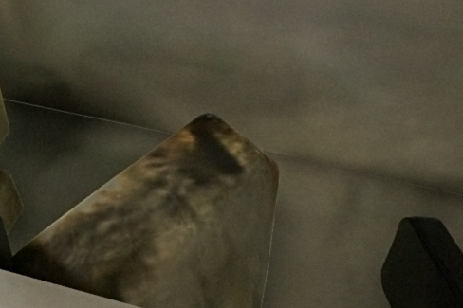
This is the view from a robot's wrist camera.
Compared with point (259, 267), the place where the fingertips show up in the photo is higher.
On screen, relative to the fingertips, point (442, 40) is higher.
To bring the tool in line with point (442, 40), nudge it right.
